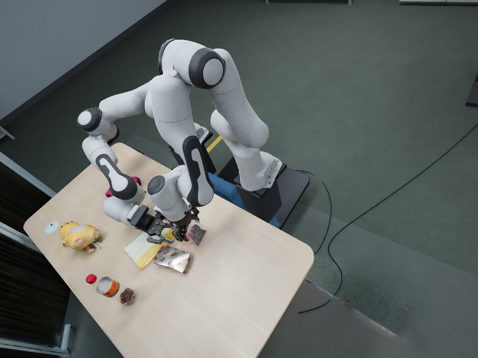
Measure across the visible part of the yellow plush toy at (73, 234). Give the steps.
Physical size ≈ 18.5 cm
Edges: (59, 232), (96, 239)
Size in the image = √((96 - 59)² + (239 - 232)²) = 38 px
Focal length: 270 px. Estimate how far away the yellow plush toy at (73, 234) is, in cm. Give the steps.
Depth = focal length · physical size / size in the image = 270 · 18.5 / 38 = 131.4 cm
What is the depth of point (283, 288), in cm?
98.4
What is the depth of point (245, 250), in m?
1.10
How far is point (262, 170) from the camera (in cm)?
119.3
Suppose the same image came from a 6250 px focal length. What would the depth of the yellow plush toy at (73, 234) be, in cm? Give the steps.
Depth = focal length · physical size / size in the image = 6250 · 18.5 / 38 = 3042.8 cm
